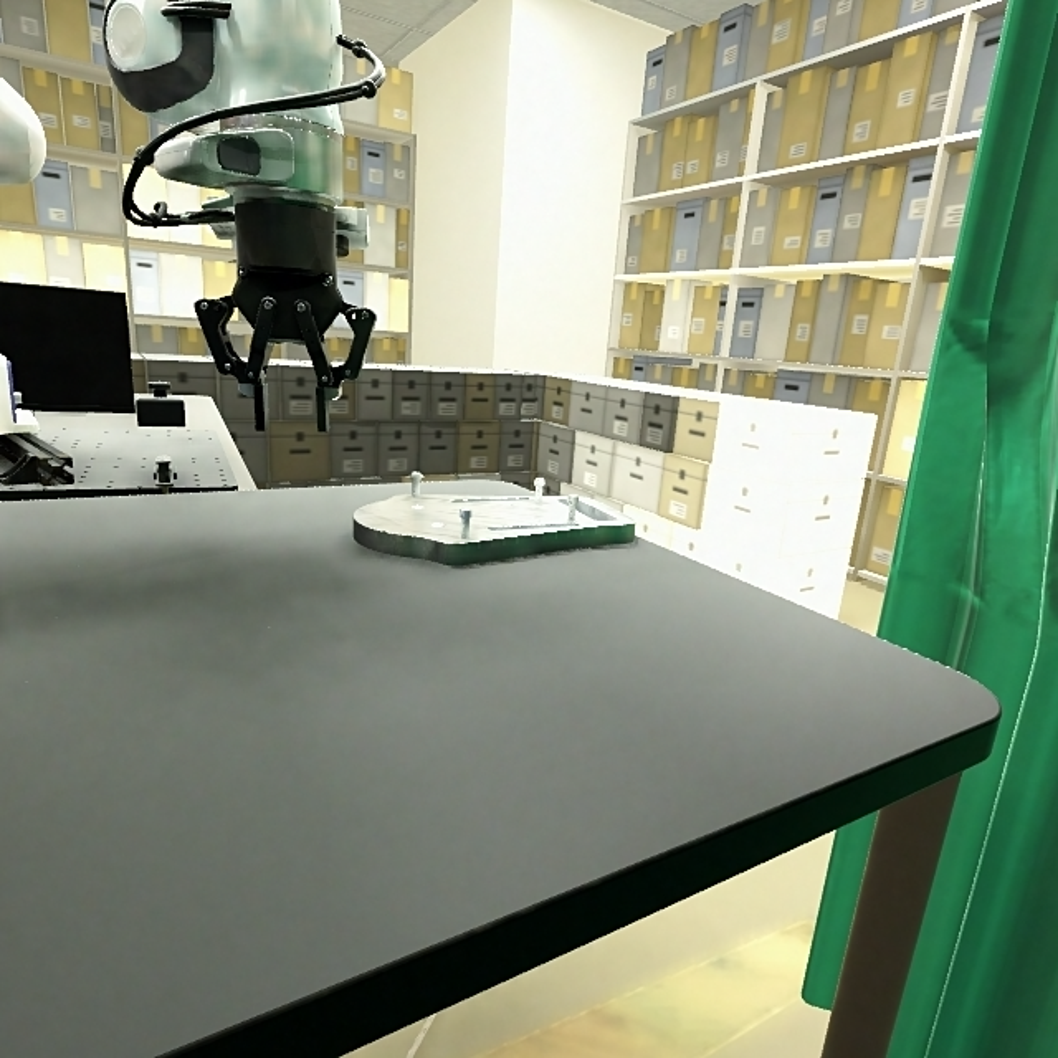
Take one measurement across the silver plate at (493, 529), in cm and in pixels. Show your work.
Real span ≈ 27.5 cm
Edge pixels: (354, 515), (634, 527)
Span in the image = √((634 − 354)² + (527 − 515)²) = 280 px
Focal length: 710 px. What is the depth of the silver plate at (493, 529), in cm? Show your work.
Depth = focal length × real span / span in the image = 710 × 27.5 / 280 = 69.7 cm
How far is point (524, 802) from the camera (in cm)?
30.9
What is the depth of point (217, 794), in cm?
30.0
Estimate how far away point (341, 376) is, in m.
0.580
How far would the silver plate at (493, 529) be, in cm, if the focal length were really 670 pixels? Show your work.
Depth = focal length × real span / span in the image = 670 × 27.5 / 280 = 65.8 cm
